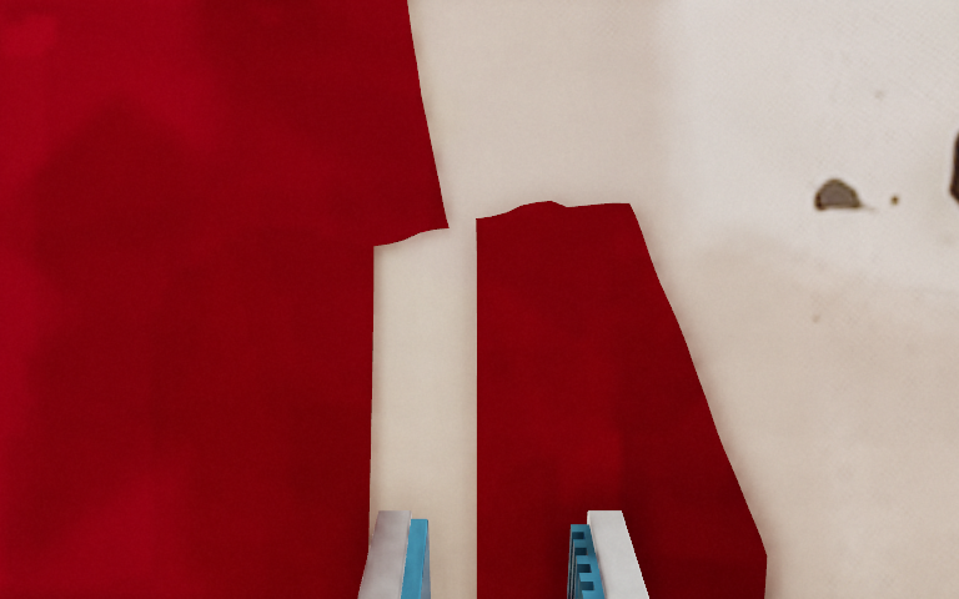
**Determine the axial distance between the fingertips and point <548, 399>. Give it in inches.**
1.7 in

**Should the hand be moved left or right to match up with point <548, 399>?**
right

**Looking at this frame, how far are the fingertips from point <73, 86>? Give it in inches.**
6.0 in

**To center the gripper on point <135, 327>, go left or right?**
left

**Along the approach vector, what's the offset from the TCP to point <135, 327>? Give it in inches.**
2.1 in

